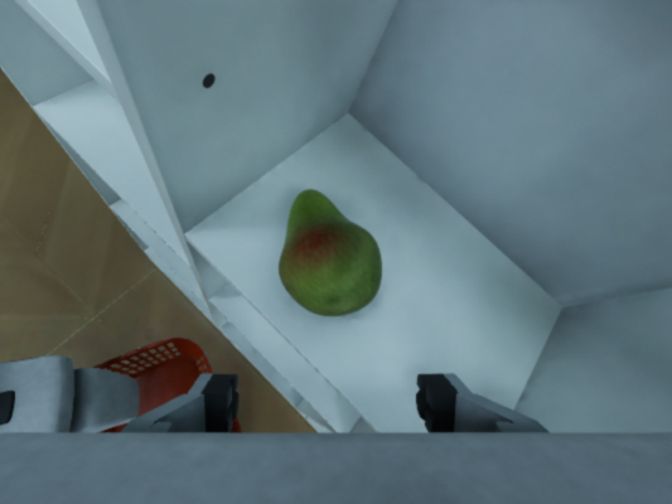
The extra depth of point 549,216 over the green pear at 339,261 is 10 centimeters.
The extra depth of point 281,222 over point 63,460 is 18 centimeters.
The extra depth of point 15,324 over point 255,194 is 45 centimeters.
